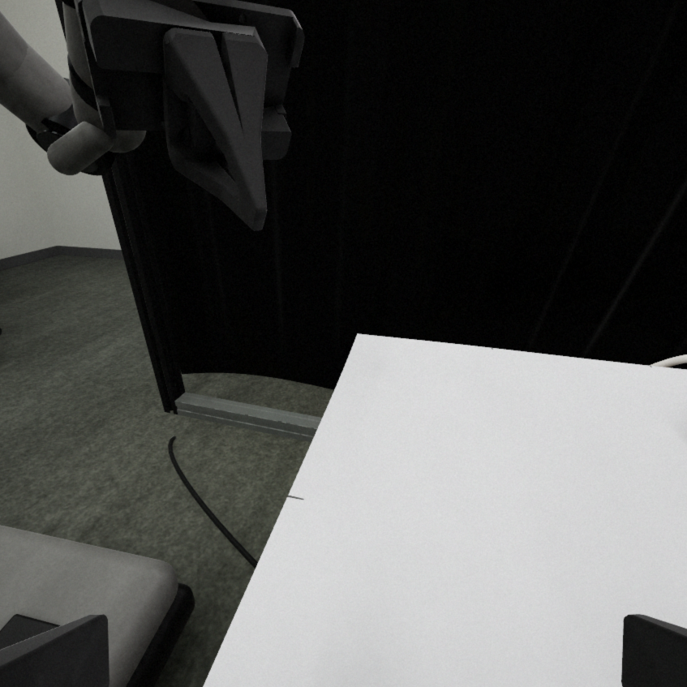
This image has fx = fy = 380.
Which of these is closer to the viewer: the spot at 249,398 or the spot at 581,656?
The spot at 581,656

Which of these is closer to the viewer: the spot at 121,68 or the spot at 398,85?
The spot at 121,68

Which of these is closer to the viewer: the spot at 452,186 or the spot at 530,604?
The spot at 530,604

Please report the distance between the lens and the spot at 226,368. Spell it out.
One thousand five hundred twenty millimetres

